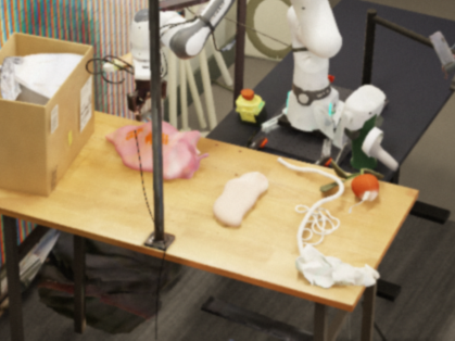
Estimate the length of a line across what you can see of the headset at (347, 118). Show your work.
Real span ≈ 21.4 cm
Edge pixels: (321, 130), (384, 103)
Apparent span = √((384 - 321)² + (130 - 103)²) = 69 px
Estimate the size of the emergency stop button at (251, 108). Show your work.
Real span ≈ 11.7 cm
Edge pixels: (251, 90), (251, 125)
Apparent span = 125 - 90 = 35 px
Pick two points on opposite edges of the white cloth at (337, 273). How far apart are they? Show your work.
Real span ≈ 21.6 cm
Edge pixels: (295, 259), (371, 285)
Apparent span = √((371 - 295)² + (285 - 259)²) = 80 px
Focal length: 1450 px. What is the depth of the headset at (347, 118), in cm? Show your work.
Depth = focal length × real span / apparent span = 1450 × 21.4 / 69 = 449.7 cm
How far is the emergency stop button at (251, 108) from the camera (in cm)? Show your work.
Depth = focal length × real span / apparent span = 1450 × 11.7 / 35 = 484.7 cm
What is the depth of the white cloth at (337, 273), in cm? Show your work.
Depth = focal length × real span / apparent span = 1450 × 21.6 / 80 = 391.5 cm
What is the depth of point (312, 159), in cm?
458.6
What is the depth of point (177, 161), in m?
4.335
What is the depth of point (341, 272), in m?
3.899
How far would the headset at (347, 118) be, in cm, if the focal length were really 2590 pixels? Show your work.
Depth = focal length × real span / apparent span = 2590 × 21.4 / 69 = 803.3 cm
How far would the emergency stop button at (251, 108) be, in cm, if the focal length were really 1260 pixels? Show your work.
Depth = focal length × real span / apparent span = 1260 × 11.7 / 35 = 421.2 cm
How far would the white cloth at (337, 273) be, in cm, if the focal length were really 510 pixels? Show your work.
Depth = focal length × real span / apparent span = 510 × 21.6 / 80 = 137.7 cm
